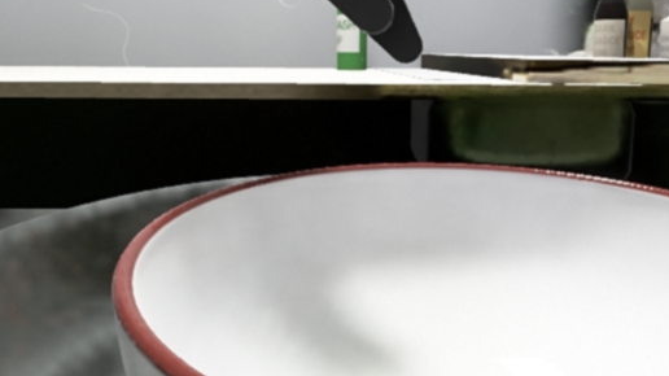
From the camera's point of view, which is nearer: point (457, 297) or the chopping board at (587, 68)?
point (457, 297)
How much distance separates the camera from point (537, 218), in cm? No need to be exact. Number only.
11
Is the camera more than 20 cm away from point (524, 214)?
No.
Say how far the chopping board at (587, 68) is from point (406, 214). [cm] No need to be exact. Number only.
82
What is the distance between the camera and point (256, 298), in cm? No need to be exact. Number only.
10
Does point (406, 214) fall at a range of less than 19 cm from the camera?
Yes.
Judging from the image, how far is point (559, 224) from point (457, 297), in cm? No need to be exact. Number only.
2
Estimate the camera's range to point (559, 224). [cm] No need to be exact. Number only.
11
